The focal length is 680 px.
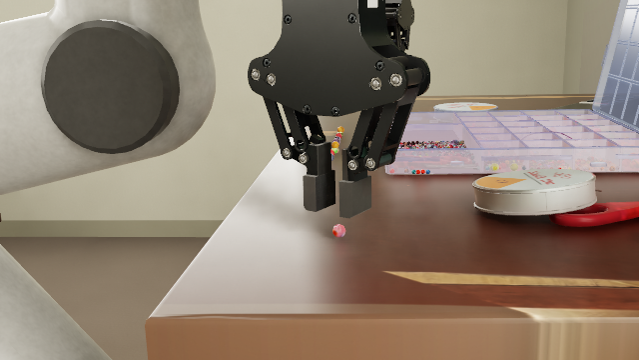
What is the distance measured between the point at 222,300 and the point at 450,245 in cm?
12.1

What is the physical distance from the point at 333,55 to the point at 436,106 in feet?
1.42

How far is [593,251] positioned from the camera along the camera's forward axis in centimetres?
32.2

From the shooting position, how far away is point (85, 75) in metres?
0.52

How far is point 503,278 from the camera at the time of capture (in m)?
0.29

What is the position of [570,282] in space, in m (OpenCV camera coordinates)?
(0.106, 0.043, 0.286)

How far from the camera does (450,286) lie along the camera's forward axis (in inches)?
11.25

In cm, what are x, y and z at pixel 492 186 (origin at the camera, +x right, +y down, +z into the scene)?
(9.6, 0.4, 37.7)

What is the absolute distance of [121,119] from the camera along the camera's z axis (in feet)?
1.74

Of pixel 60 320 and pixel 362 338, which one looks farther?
pixel 60 320

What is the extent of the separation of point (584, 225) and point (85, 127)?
1.226 ft

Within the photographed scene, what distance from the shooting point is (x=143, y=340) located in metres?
1.93

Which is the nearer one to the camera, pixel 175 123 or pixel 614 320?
pixel 614 320

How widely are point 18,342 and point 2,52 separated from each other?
0.865ft

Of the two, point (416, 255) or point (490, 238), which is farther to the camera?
point (490, 238)

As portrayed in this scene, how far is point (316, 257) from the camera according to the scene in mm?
325

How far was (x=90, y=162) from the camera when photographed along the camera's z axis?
1.892ft
